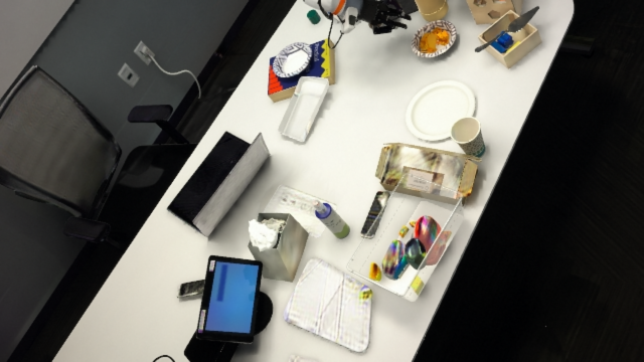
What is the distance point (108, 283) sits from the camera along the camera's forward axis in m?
2.611

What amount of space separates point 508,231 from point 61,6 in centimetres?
213.4

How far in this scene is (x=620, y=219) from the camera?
2.696m

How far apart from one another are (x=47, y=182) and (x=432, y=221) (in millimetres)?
1721

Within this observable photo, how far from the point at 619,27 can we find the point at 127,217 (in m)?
2.177

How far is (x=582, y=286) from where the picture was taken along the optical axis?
103.82 inches

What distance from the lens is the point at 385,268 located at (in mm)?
2114

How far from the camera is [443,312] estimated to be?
2818mm

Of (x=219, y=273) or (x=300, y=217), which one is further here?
(x=300, y=217)

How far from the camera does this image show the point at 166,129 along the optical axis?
328.8cm

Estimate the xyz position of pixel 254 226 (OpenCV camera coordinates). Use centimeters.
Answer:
(-20.0, 13.5, 223.1)

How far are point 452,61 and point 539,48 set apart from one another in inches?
10.83

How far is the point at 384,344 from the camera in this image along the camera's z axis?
2034 mm

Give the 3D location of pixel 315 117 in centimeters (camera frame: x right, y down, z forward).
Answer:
(-2.2, -21.6, 257.1)

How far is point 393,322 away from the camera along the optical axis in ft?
6.743

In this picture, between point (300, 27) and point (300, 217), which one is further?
point (300, 27)

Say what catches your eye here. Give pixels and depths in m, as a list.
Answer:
- tablet (230, 281): 2.196 m
- patterned paper cup (471, 137): 2.206 m
- plastic lid (321, 303): 2.175 m
- clear plastic bin (412, 202): 2.188 m
- white plate (424, 110): 2.376 m
- chair (64, 176): 3.135 m

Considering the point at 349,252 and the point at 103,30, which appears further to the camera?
the point at 103,30
